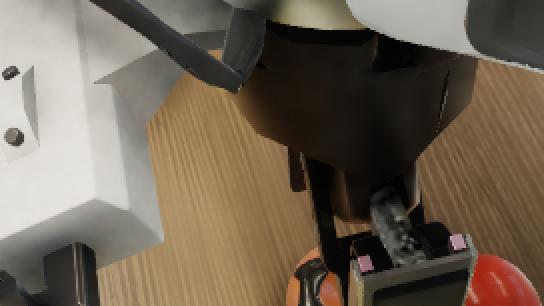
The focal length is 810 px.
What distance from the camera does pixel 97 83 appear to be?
0.171 metres

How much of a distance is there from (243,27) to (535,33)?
58 millimetres

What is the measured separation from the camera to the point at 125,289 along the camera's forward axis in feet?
1.279

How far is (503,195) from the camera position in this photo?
407mm

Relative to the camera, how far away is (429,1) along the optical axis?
164 millimetres

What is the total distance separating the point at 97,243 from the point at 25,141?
0.026 meters

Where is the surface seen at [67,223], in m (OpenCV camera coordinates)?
(-0.040, 0.013, 0.154)

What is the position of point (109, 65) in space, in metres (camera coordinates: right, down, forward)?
(-0.035, -0.019, 0.175)

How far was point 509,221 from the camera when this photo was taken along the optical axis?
398 mm

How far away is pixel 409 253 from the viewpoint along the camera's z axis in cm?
22.3

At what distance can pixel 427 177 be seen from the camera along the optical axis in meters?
0.417

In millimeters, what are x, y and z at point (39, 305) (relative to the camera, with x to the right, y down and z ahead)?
(-46, 30, 154)

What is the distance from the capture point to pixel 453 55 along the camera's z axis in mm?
203

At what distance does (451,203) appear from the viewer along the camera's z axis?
406mm
